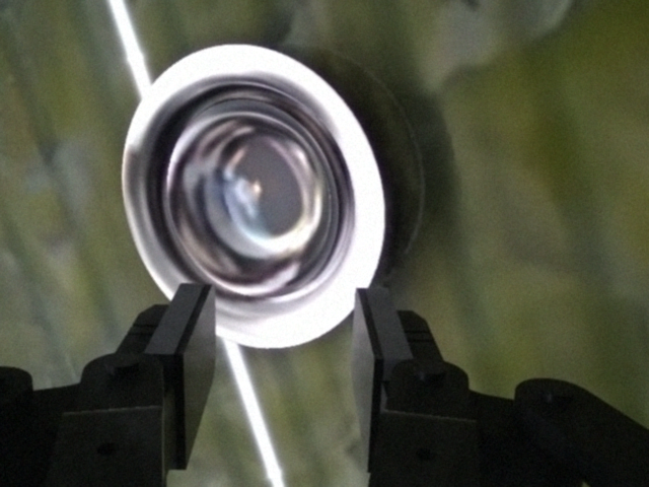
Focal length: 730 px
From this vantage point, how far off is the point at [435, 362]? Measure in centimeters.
11.5
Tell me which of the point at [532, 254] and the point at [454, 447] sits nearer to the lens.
point at [454, 447]
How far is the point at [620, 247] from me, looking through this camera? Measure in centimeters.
21.3
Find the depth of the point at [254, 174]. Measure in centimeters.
26.0
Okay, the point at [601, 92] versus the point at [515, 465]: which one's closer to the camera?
point at [515, 465]
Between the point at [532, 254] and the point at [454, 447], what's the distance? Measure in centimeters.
14.9
